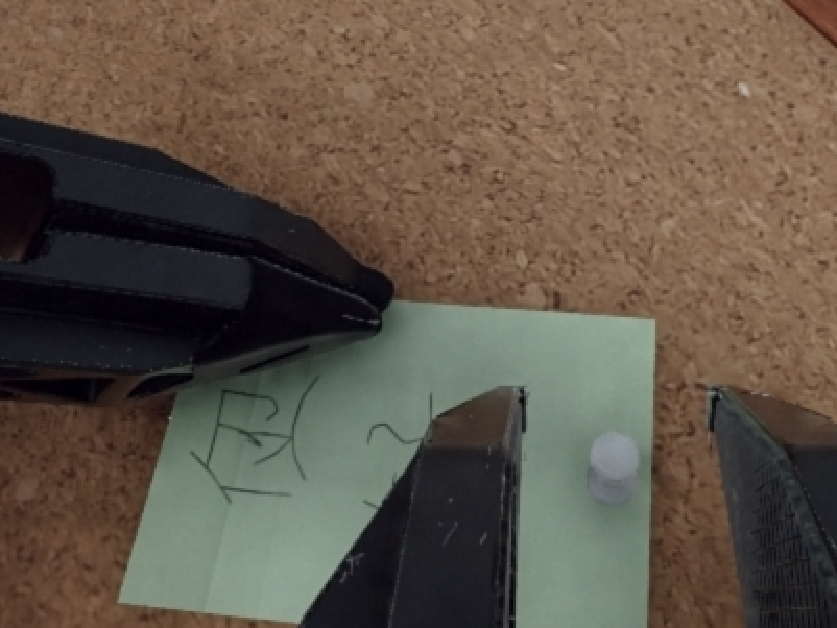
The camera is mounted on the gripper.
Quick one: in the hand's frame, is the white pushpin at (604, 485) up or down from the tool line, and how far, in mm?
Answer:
down by 25 millimetres
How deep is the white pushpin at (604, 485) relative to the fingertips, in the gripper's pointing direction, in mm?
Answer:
approximately 16 millimetres
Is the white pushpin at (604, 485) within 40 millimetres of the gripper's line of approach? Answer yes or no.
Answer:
yes
